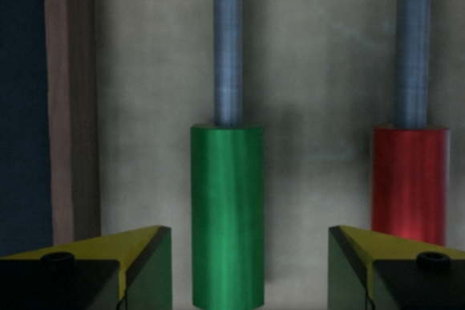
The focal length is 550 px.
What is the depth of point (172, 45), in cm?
14.4
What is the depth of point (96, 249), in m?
0.075
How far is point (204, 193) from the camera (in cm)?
13.1
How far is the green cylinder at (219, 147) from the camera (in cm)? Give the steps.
Real size ≈ 1.8 cm
Edges: (190, 147), (264, 147)
Size in the image = 264 - 190 = 74 px
Depth = focal length · real size / size in the image = 550 · 1.8 / 74 = 13.4 cm
